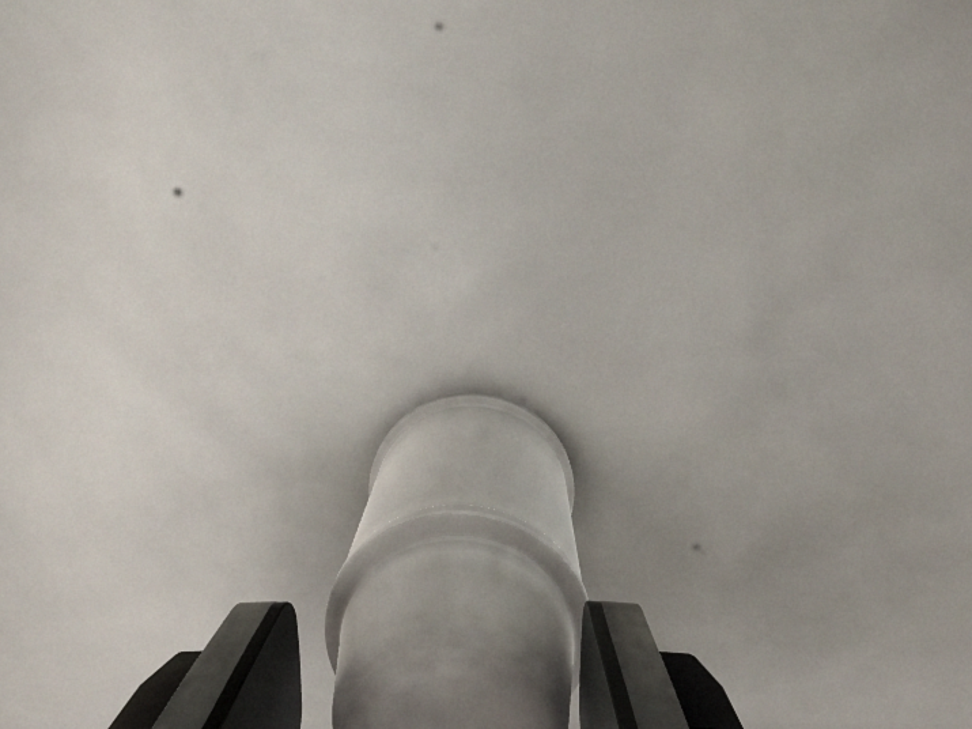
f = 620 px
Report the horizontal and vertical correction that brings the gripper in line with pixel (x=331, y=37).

25 mm left and 92 mm up

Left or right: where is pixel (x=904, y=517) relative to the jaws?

Right

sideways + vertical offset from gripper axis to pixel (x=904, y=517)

101 mm right and 10 mm down

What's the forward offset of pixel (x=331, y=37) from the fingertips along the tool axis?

61 mm

